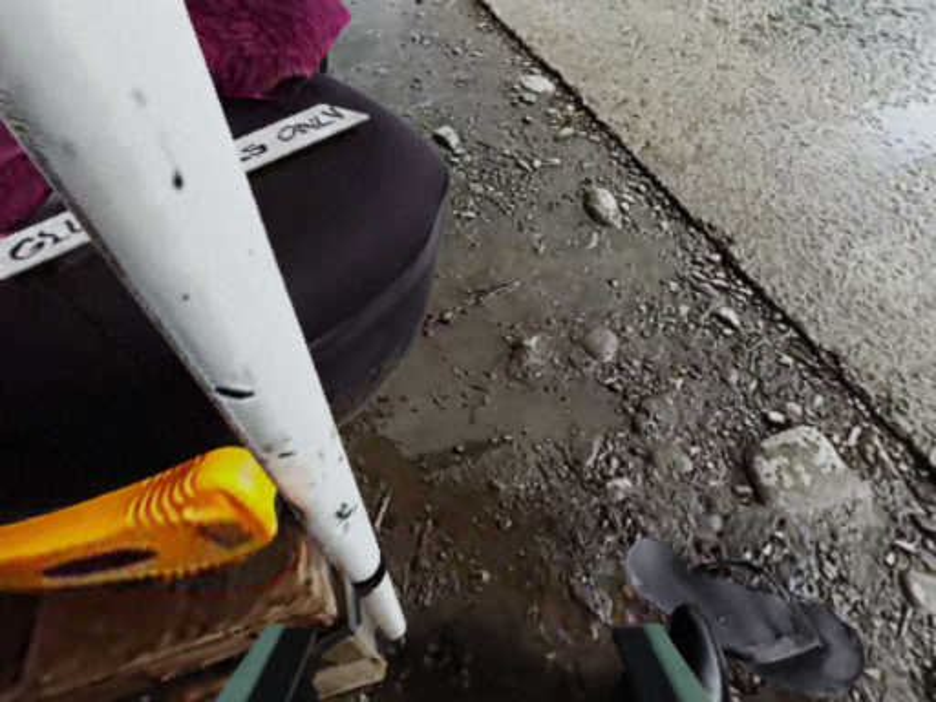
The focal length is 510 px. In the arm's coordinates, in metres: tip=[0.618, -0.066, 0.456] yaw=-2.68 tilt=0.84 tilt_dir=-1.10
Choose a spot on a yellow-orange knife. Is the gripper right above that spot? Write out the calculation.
Yellow-orange knife: pixel (116, 543)
Spot straight below the gripper: below the picture
Error right in the picture ≈ -0.105 m
Error up in the picture ≈ 0.022 m
Picture right, in the arm's axes = (cos(yaw), sin(yaw)) = (cos(-2.68), sin(-2.68)) = (-0.895, -0.445)
Picture up, in the arm's axes = (-sin(yaw), cos(yaw)) = (0.445, -0.895)
Move = error right × picture right + error up × picture up = -0.105 × (-0.895, -0.445) + 0.022 × (0.445, -0.895) = (0.104, 0.027) m
Goal = tip + move = (0.618, -0.066) + (0.104, 0.027) = (0.722, -0.039) m
Length of the move = √(0.104² + 0.027²) = 0.107 m
Lined up (within 0.02 m)? 0.107 ≥ 0.02, so no
